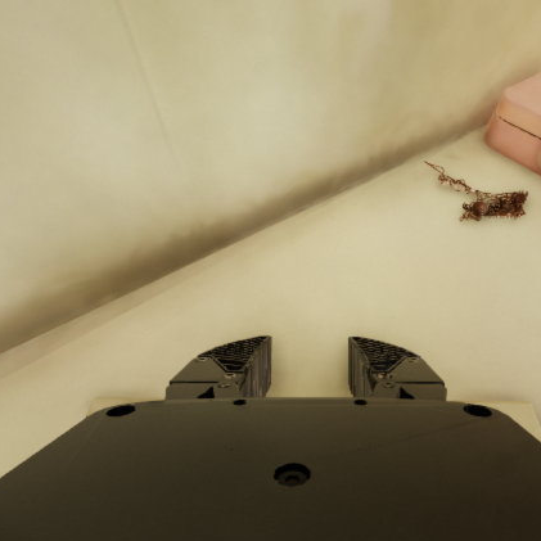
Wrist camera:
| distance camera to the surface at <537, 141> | 26 cm. |
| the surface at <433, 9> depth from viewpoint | 20 cm. |
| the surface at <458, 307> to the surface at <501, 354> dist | 4 cm. |
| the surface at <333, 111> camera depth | 22 cm. |
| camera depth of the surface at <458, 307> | 22 cm. |
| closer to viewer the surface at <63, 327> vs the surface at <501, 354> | The surface at <501, 354>. |
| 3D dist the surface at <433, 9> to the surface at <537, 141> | 16 cm. |
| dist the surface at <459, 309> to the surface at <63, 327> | 25 cm. |
